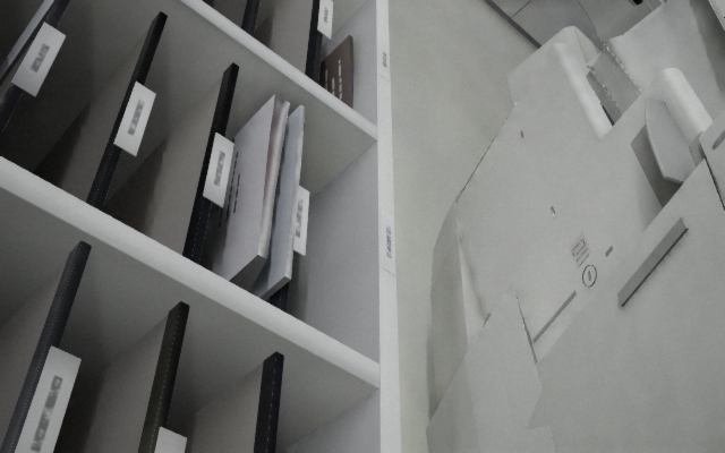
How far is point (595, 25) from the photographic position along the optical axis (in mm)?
1358

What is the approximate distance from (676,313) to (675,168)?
0.118m

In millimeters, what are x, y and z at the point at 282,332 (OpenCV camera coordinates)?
(-46, 61, 488)

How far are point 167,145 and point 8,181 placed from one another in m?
0.270

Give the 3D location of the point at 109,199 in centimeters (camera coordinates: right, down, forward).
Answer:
(-22.1, -2.3, 74.4)

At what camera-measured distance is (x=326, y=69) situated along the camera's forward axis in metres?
0.854

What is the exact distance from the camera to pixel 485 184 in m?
0.913

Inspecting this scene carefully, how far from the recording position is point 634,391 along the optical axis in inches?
21.20

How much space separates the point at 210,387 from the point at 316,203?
0.806ft

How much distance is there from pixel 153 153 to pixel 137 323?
0.837 feet

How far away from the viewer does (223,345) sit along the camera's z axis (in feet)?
1.617

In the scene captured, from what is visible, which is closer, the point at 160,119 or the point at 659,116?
the point at 659,116

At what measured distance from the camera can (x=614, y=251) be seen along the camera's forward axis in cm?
68.2

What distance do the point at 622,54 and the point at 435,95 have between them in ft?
2.627

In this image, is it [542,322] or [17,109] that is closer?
[17,109]

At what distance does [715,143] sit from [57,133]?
1.633 feet

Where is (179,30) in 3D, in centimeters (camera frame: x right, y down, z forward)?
(-13.5, -14.5, 62.7)

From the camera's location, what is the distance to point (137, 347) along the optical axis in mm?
484

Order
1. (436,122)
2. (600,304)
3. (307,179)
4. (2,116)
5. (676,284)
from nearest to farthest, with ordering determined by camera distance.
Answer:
(2,116), (676,284), (600,304), (307,179), (436,122)

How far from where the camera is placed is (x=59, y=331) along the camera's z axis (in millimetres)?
393

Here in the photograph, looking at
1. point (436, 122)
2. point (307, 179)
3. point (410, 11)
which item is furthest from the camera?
point (410, 11)

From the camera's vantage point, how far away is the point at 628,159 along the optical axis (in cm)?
68.4
